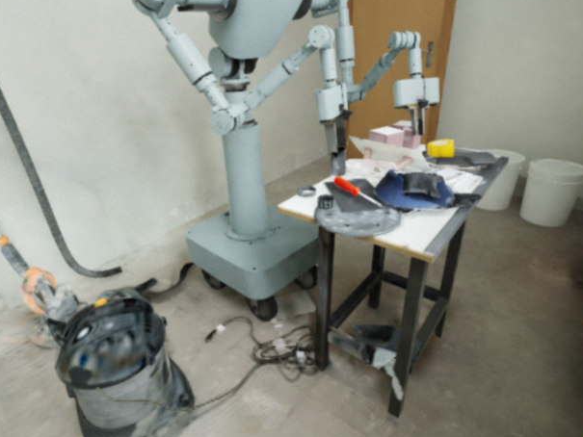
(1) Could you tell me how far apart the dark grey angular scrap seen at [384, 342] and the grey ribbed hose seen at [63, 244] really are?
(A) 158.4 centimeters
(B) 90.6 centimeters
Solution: (A) 158.4 centimeters
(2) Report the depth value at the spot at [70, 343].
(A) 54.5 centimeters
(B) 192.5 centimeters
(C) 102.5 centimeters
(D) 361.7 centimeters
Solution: (C) 102.5 centimeters
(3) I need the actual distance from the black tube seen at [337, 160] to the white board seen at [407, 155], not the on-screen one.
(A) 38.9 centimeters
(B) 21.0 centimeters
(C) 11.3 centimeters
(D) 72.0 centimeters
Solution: (B) 21.0 centimeters
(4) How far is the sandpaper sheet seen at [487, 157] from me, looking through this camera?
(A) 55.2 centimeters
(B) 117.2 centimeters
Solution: (B) 117.2 centimeters
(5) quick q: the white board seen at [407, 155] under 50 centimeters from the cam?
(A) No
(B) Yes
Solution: (A) No
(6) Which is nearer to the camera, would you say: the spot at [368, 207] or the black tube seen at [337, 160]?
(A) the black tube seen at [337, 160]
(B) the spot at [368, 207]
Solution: (B) the spot at [368, 207]
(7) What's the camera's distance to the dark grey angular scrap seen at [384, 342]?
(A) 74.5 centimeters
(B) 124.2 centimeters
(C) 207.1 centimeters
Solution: (B) 124.2 centimeters
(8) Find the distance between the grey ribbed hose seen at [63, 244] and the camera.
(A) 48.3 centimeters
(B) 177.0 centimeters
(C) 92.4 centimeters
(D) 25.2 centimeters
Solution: (B) 177.0 centimeters
